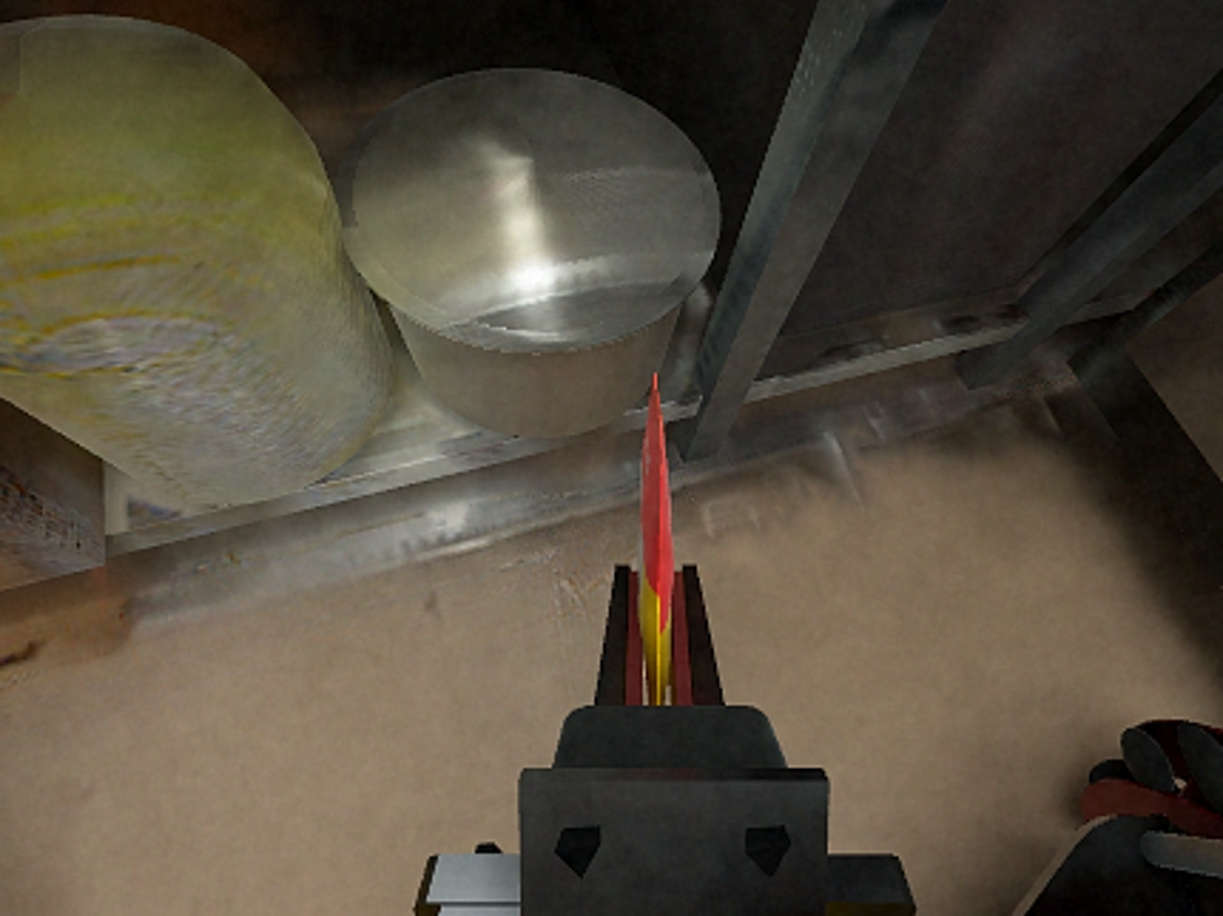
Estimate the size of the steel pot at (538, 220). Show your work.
True size ≈ 24.5 cm
Edge pixels: (341, 159), (676, 317)
Size in the image = √((676 − 341)² + (317 − 159)²) = 370 px
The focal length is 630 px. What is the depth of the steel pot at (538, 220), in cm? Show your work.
Depth = focal length × true size / size in the image = 630 × 24.5 / 370 = 41.7 cm
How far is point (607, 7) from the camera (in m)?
0.69
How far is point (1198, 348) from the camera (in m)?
0.52
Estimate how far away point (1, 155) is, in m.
0.27
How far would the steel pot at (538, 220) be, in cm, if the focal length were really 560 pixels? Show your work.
Depth = focal length × true size / size in the image = 560 × 24.5 / 370 = 37.1 cm
